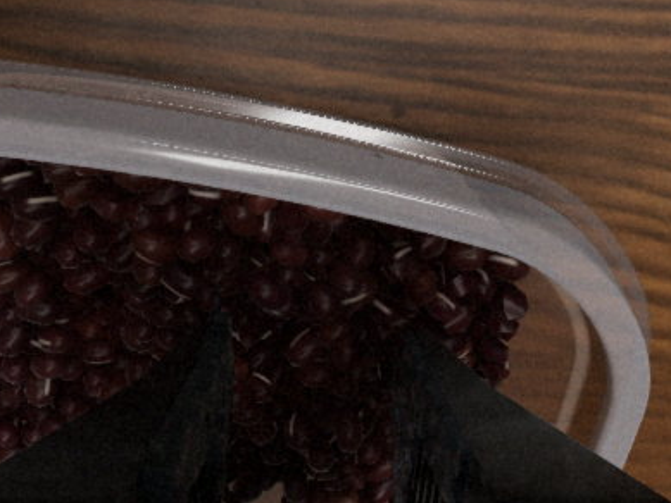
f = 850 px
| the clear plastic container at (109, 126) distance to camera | 116 mm |
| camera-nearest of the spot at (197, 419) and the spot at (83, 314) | the spot at (197, 419) |
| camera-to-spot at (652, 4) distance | 185 mm |
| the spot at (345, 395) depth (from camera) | 175 mm |
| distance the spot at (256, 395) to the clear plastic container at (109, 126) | 81 mm |
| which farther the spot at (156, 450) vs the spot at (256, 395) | the spot at (256, 395) |
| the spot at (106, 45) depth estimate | 185 mm |
